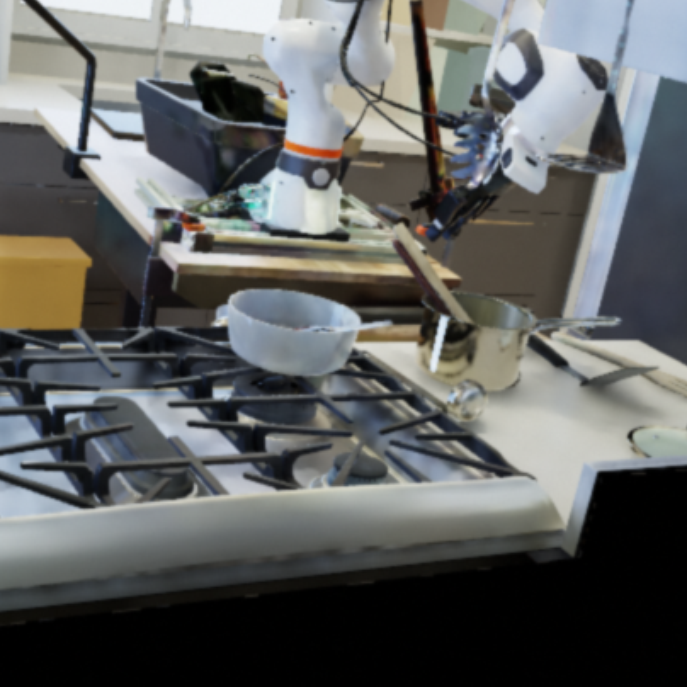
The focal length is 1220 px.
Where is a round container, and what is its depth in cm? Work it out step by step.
Position in the image: (266, 320)
Opposite edges: (228, 322), (353, 343)
Size in pixels = √((353 - 228)² + (343 - 322)²) = 127 px
Actual size ≈ 16.4 cm
Depth = focal length × actual size / size in pixels = 1220 × 16.4 / 127 = 157.5 cm
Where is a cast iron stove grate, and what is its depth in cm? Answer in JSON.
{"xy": [60, 453], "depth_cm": 128.9}
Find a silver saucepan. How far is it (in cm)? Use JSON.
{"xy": [437, 347], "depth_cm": 175.4}
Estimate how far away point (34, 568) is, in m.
1.052
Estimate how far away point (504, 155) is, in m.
1.759
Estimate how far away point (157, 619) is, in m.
1.093
